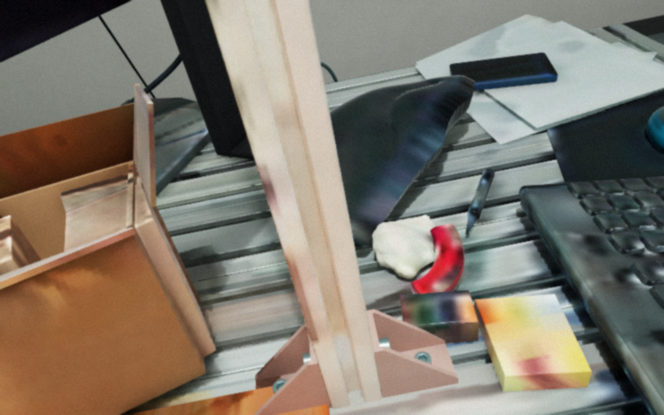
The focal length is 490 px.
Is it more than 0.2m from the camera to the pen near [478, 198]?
Yep.

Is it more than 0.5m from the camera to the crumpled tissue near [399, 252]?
Nope.

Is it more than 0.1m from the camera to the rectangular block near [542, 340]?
Yep.

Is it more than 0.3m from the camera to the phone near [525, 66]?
Yep.

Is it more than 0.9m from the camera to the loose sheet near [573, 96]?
Nope.

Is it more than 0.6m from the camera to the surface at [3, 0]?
Nope.

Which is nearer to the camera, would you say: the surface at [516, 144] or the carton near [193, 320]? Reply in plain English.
Going with the carton near [193, 320].

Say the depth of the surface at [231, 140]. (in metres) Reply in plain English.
0.51m, roughly.

